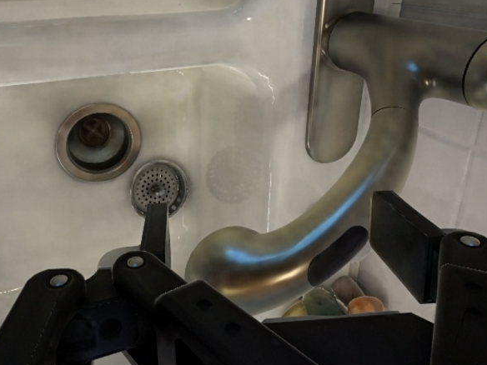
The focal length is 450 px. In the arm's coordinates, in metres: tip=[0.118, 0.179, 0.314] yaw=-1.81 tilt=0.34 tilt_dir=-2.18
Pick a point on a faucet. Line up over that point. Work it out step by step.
Faucet: pixel (301, 259)
Spot straight below the gripper: (119, 70)
Error right in the picture ~ 0.042 m
Error up in the picture ~ -0.057 m
Picture right, in the arm's axes = (cos(yaw), sin(yaw)) = (cos(-1.81), sin(-1.81)) = (-0.237, -0.972)
Picture up, in the arm's axes = (-sin(yaw), cos(yaw)) = (0.972, -0.237)
Move = error right * picture right + error up * picture up = 0.042 * (-0.237, -0.972) + (-0.057) * (0.972, -0.237) = (-0.065, -0.027) m
Goal = tip + move = (0.118, 0.179) + (-0.065, -0.027) = (0.053, 0.152) m
Distance to move = sqrt((-0.065)**2 + (-0.027)**2) = 0.070 m
Lined up already (within 0.02 m)? 0.070 >= 0.02, so no
